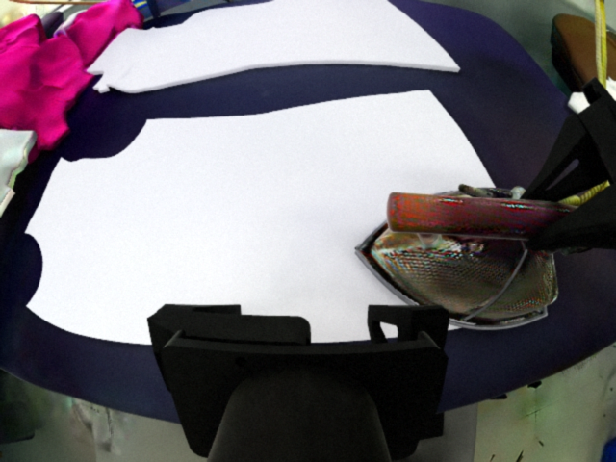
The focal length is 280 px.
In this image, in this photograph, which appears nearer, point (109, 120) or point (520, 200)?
point (520, 200)

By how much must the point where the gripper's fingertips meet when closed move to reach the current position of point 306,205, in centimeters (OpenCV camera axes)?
(0.1, -8.2, 7.4)

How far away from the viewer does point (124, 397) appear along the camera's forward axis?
19.7 centimetres

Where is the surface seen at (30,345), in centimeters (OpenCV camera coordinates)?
(-34.8, 14.3, 21.0)

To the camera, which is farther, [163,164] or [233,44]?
[233,44]

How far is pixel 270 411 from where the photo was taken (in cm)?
6.4

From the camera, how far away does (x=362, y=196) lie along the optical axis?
0.27 meters

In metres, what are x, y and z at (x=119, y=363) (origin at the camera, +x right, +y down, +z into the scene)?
(-0.183, 0.128, 0.210)

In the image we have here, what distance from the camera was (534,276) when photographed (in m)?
0.18

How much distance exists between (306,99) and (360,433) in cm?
34.1

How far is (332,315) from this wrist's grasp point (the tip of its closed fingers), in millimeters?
44

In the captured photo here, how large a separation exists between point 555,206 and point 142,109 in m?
0.48

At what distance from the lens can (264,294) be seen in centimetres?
23.5

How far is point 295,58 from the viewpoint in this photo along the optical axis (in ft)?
1.15

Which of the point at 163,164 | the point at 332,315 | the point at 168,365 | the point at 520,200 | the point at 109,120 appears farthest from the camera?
the point at 109,120

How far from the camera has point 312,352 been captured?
0.285ft

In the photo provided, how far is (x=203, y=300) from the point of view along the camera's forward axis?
0.23 metres

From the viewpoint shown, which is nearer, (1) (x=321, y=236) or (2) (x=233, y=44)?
(1) (x=321, y=236)

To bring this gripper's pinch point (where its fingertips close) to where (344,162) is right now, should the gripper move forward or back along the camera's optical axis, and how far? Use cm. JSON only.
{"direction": "forward", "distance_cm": 9.1}

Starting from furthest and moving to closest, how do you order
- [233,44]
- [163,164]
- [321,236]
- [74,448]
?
[74,448] → [233,44] → [163,164] → [321,236]

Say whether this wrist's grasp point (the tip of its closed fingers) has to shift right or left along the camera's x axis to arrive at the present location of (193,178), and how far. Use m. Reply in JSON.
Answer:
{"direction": "left", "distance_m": 0.119}

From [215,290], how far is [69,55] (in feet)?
1.96

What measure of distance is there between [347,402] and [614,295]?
424 mm

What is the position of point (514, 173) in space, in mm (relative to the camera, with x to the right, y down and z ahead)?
(254, -71, 278)

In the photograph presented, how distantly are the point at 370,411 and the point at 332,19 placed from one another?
1.722 ft

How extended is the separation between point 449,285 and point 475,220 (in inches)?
2.82

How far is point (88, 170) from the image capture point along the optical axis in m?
0.30
